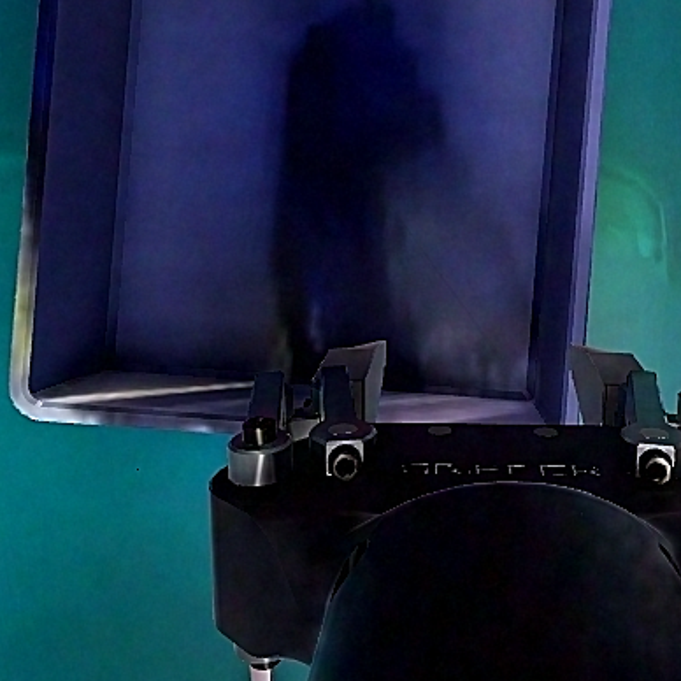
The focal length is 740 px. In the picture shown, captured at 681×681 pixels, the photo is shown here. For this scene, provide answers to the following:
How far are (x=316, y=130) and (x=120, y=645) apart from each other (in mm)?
231

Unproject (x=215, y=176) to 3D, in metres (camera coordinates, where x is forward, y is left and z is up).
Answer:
(0.313, 0.051, 0.069)

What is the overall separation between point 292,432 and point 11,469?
21.5cm

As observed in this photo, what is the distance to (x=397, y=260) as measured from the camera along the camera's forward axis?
0.307 m

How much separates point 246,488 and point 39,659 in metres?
0.274

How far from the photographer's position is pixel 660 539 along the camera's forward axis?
0.308 feet

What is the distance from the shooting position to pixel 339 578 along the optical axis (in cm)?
10.0

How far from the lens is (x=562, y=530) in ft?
0.264

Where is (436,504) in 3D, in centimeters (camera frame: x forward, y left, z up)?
(9.1, -1.2, -2.0)

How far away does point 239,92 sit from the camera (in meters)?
0.308

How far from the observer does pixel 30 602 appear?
1.138 ft

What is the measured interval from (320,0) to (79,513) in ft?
0.777

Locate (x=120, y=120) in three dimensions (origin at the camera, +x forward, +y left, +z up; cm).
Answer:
(31.1, 8.8, 9.1)

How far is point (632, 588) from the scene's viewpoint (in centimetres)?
7.3

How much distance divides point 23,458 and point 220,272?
11.3 cm

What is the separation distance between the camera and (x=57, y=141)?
273 millimetres

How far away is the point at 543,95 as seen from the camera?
0.290 meters
